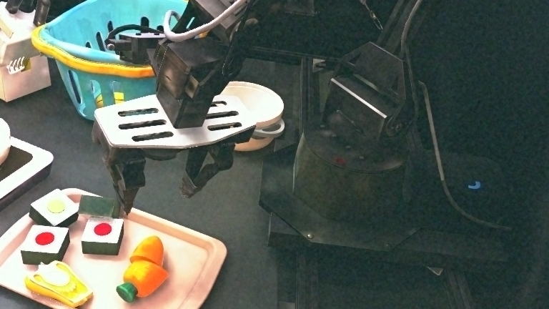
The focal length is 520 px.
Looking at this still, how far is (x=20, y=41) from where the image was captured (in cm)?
71.3

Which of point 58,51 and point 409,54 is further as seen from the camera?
point 58,51

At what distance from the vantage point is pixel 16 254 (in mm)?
540

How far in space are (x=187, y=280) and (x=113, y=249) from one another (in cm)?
8.5

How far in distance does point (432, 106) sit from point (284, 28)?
314 mm

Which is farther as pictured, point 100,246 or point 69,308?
point 100,246

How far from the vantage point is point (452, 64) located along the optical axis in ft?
2.55

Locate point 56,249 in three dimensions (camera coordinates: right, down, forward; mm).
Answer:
(-220, 96, 527)

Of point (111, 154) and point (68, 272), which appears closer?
point (111, 154)

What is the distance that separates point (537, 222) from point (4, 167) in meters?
0.62

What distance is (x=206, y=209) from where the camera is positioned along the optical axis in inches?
25.21

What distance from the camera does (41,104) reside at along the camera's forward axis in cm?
77.8

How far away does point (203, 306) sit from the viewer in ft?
1.72

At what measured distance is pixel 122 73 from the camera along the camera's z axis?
645mm

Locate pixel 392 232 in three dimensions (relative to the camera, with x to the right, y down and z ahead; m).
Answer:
(0.133, 0.088, 0.589)

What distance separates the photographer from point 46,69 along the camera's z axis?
0.79 m

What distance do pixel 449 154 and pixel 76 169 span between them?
1.559ft
